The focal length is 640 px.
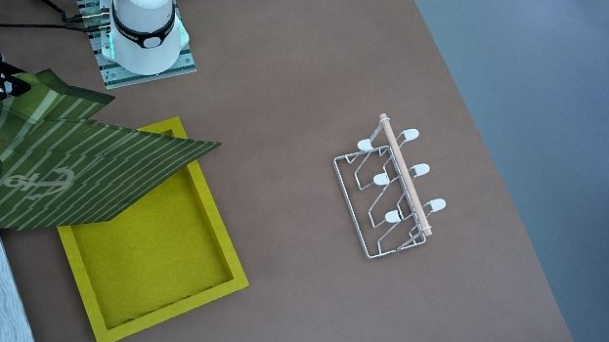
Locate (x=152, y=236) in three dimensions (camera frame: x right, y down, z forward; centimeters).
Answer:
(-29.7, 12.9, 126.3)

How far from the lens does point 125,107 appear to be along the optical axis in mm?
1353

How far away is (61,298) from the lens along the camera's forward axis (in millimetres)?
1194

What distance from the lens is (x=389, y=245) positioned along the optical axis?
1360mm

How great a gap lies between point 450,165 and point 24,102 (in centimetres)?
99.3

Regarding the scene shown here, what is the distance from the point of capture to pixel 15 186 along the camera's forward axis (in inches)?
34.82

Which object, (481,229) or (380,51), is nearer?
(481,229)

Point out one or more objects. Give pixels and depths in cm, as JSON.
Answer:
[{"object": "white wire rack", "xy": [411, 190], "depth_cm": 121.6}]

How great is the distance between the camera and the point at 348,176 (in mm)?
1398

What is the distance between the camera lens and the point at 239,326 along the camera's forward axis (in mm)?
1239

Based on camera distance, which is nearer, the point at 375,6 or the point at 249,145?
the point at 249,145

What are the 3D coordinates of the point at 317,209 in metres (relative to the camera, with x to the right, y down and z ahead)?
(0.027, 0.081, 1.357)

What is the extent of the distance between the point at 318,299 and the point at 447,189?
391mm

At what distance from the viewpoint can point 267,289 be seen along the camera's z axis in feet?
4.18

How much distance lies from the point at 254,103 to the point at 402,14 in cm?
45.3

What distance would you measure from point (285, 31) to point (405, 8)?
316mm

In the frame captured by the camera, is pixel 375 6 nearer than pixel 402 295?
No

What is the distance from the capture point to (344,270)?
4.335ft
